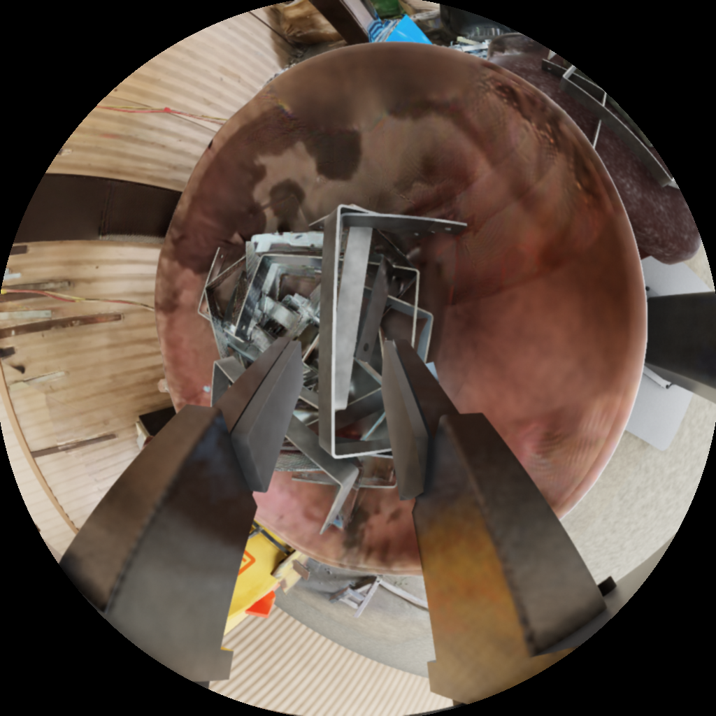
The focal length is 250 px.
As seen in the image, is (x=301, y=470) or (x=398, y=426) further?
(x=301, y=470)

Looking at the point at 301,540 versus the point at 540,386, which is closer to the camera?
the point at 540,386

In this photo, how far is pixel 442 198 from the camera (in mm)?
140

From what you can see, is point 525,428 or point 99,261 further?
point 99,261

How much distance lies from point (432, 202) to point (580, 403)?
15.5cm

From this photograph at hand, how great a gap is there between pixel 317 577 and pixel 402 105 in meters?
1.703

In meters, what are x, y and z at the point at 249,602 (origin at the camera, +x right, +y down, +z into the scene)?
(-0.424, 0.960, 0.580)

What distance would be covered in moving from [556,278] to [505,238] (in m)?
0.041

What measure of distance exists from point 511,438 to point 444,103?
0.187 metres

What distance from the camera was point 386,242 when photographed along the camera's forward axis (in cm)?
20.3

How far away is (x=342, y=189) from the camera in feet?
0.611

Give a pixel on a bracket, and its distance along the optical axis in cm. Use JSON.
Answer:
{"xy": [331, 234], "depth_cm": 12.7}

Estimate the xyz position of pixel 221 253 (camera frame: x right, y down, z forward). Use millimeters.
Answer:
(-153, -117, 235)

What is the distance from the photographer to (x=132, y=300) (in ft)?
2.202

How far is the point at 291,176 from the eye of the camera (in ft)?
0.626

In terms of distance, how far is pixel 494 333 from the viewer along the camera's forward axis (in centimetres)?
14.1

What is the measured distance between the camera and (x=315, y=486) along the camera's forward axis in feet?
0.717

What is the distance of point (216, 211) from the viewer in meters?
0.210
